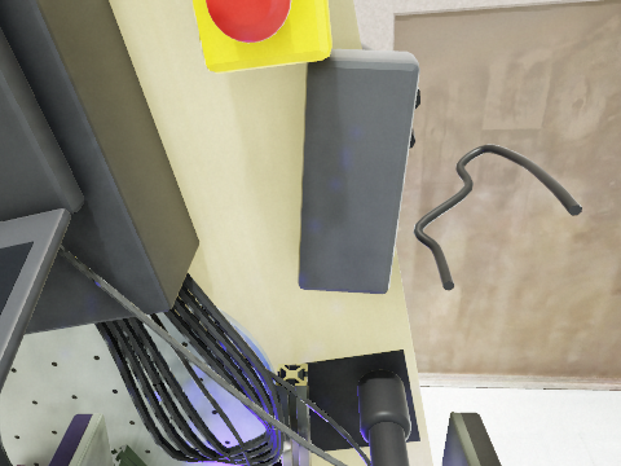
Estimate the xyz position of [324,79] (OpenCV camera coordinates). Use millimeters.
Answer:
(8, -87, 298)

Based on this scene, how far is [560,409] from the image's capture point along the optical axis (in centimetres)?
172.5

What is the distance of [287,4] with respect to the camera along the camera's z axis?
229mm

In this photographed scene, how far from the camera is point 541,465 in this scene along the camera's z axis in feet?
5.09

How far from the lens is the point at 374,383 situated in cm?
43.0

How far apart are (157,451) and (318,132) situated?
1.188 ft

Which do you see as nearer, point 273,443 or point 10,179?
point 10,179

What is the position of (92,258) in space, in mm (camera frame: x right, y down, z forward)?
(-127, 15, 302)

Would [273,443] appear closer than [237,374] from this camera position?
No

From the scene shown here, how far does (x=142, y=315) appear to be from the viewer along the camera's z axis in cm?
29.9

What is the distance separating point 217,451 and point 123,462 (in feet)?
0.35

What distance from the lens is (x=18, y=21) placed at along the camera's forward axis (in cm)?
24.0

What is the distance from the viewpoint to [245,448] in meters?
0.44

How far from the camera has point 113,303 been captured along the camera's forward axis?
1.043ft

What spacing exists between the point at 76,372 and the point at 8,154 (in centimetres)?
26.4

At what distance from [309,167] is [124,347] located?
201 millimetres

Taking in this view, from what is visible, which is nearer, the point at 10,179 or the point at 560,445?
the point at 10,179

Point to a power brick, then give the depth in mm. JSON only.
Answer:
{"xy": [361, 229], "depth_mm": 344}
